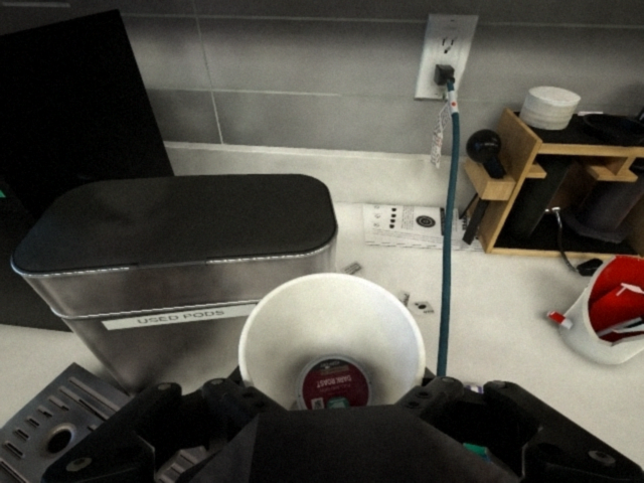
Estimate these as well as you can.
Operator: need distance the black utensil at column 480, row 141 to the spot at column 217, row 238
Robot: 409 mm.
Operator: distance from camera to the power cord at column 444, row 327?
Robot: 306 mm.
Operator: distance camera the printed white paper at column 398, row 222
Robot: 598 mm.
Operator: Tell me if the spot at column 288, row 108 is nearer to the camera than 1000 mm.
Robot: Yes.
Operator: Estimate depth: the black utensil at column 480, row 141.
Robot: 467 mm.
